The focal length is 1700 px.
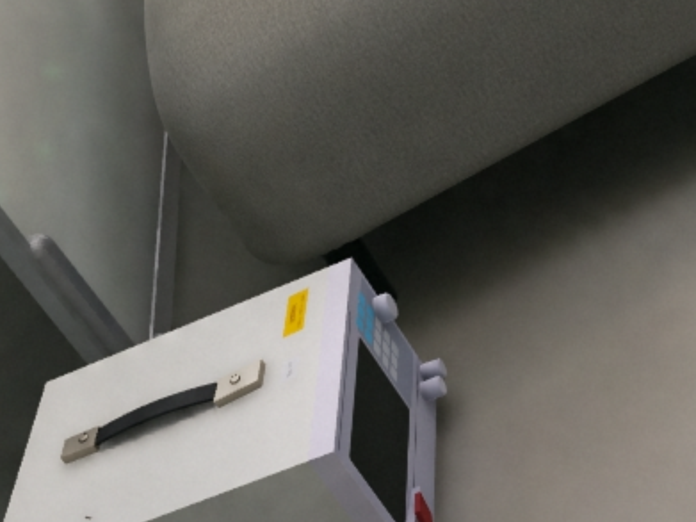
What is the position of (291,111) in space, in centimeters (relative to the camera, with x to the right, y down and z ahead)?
(-5.0, -13.1, 149.6)

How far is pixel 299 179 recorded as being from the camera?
5.022 ft

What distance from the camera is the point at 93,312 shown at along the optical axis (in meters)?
1.65

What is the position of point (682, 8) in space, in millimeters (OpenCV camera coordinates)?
(295, -223, 1488)

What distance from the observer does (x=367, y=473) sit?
131.0cm

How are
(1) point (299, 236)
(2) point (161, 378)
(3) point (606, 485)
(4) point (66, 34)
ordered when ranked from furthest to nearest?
1. (4) point (66, 34)
2. (1) point (299, 236)
3. (2) point (161, 378)
4. (3) point (606, 485)

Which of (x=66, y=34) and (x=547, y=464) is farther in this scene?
(x=66, y=34)

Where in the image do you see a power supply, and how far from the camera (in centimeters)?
(319, 451), 127.4 centimeters

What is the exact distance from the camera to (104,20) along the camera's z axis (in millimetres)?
2164

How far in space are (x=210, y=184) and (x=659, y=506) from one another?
1.700ft

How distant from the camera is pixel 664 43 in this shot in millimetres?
1504

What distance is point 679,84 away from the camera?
1.74m

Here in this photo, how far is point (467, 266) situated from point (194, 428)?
40.8 cm

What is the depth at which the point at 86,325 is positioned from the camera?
1.65 m

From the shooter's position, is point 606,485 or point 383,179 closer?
point 606,485

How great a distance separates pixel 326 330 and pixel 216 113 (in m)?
0.24

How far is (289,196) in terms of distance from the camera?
5.054 feet

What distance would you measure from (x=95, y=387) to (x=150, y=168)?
59.6 centimetres
